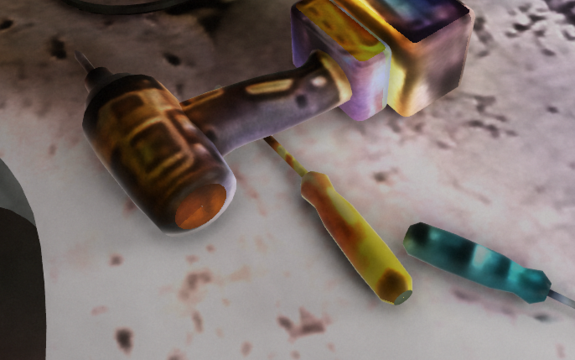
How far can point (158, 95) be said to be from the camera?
0.441 meters

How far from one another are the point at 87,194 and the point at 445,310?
9.48 inches

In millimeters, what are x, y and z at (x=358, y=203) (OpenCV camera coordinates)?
(45, 15, 457)

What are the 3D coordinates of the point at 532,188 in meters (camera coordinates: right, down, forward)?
(0.157, 0.005, 0.457)

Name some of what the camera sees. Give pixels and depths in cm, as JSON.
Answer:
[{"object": "black power cord", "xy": [121, 9], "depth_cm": 57.2}, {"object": "teal handled screwdriver", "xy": [461, 252], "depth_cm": 40.6}]

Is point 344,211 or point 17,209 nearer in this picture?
point 344,211

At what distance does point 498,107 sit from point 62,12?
35.4 cm

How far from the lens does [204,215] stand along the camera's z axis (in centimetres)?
43.0

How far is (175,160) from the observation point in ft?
1.335

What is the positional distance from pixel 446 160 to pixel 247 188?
0.133 metres

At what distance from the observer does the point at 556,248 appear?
430 millimetres

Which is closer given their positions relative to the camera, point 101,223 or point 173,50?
point 101,223

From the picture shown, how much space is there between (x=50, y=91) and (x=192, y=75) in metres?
0.106

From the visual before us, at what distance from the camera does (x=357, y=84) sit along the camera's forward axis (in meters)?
0.460

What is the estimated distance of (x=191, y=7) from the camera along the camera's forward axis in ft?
1.902

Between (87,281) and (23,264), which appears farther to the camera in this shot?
(23,264)

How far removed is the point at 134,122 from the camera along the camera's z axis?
42.4cm

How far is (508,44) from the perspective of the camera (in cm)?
53.6
